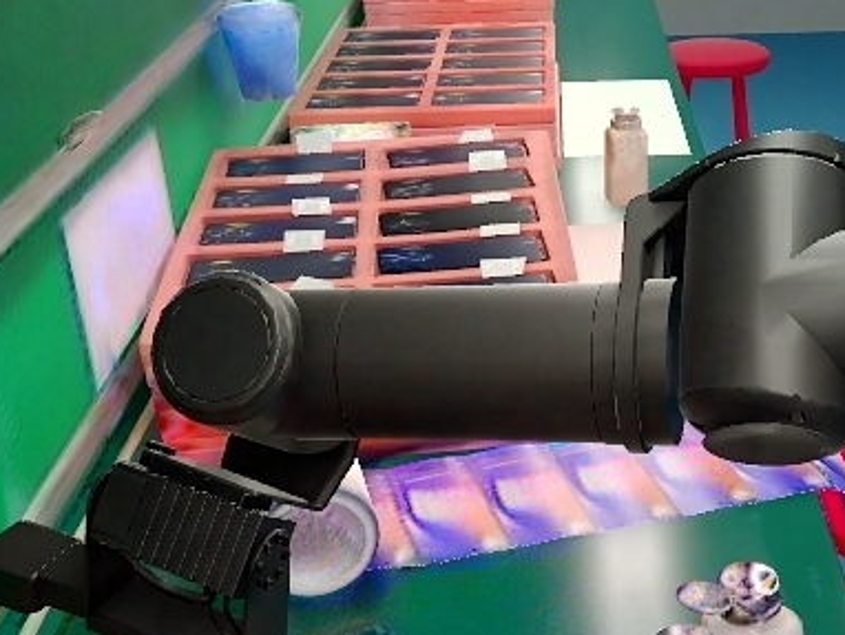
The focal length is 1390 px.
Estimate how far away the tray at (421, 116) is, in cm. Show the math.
True size ≈ 37.3 cm
Opposite edges: (310, 79), (555, 73)
Size in pixels = √((555 - 310)² + (79 - 73)²) = 245 px
Distance from the camera = focal length × true size / size in pixels = 1390 × 37.3 / 245 = 211.6 cm
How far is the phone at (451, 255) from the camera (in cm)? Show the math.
True size ≈ 16.1 cm
Opposite edges: (378, 262), (541, 248)
Size in pixels = √((541 - 378)² + (262 - 248)²) = 164 px
Distance from the camera = focal length × true size / size in pixels = 1390 × 16.1 / 164 = 136.5 cm
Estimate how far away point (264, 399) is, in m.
0.638
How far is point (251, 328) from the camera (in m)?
0.639
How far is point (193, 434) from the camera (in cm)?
122.7
